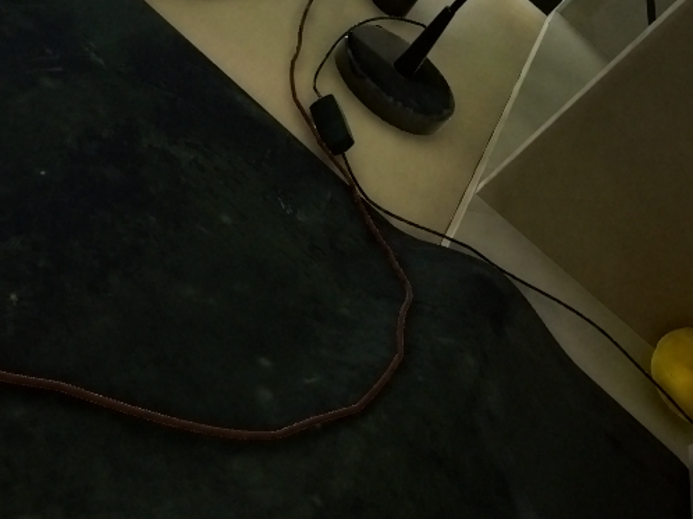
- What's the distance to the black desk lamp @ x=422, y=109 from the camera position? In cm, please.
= 59.3
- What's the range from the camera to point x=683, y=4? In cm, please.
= 44.5
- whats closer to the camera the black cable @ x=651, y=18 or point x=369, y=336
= point x=369, y=336
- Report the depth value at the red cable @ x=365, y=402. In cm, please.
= 35.2
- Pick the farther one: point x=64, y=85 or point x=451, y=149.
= point x=451, y=149
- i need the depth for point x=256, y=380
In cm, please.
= 34.4
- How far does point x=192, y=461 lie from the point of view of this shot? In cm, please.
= 29.8
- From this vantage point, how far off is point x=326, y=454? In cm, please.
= 32.6
